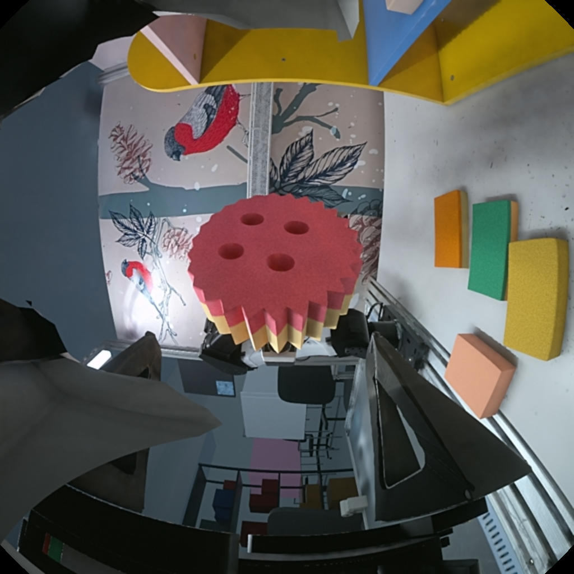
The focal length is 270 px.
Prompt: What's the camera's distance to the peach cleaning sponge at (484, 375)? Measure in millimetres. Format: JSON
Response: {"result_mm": 235}

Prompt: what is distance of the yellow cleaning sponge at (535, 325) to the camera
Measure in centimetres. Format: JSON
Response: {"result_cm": 16.9}

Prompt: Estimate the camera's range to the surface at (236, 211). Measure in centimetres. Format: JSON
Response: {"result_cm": 16.7}

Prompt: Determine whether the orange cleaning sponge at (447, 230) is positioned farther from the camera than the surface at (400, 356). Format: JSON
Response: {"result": true}

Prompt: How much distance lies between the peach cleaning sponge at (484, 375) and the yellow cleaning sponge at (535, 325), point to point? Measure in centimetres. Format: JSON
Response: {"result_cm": 9.3}

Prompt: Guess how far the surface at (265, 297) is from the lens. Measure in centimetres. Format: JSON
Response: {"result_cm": 12.5}

